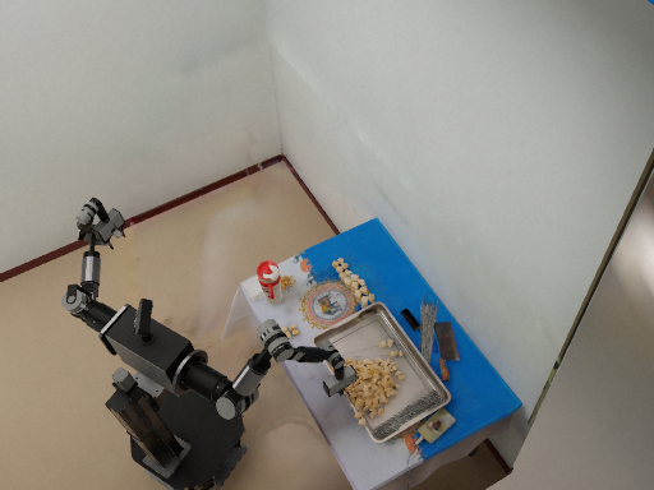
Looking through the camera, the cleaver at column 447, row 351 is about 312 cm away.
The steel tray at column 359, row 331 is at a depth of 322 cm.
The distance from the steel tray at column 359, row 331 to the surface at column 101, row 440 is 169 cm.
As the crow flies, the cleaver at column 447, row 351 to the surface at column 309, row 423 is 106 cm.
